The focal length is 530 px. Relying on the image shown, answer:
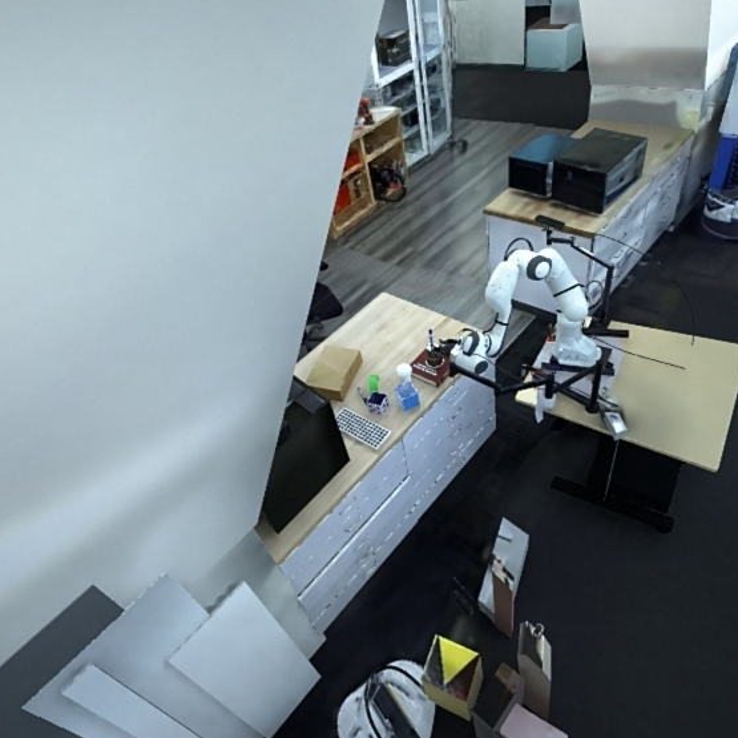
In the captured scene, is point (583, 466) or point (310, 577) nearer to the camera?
point (310, 577)

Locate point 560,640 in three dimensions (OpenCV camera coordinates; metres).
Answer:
(0.912, 1.296, 2.566)

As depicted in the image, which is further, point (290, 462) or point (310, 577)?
point (310, 577)

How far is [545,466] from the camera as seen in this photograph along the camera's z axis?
324.3 cm

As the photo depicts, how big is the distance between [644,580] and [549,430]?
94.0 cm

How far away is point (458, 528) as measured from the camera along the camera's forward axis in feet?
10.026

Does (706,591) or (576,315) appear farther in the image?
(706,591)

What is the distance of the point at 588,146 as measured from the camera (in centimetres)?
354.4

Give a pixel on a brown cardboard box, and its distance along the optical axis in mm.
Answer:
(342,367), 2769 mm

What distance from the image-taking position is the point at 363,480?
2412 millimetres

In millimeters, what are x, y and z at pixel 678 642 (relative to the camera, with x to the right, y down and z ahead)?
(1415, 1254, 2479)

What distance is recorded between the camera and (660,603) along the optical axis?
2608mm

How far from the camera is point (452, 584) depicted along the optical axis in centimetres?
283.8

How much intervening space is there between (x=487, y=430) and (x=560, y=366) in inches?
30.64

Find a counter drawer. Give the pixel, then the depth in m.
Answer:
[330, 548], 2.425 m

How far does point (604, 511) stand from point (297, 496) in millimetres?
1789

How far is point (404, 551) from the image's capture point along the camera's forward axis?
3015mm

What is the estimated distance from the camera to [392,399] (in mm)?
2663

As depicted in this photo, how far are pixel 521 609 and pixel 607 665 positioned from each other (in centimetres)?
41.8
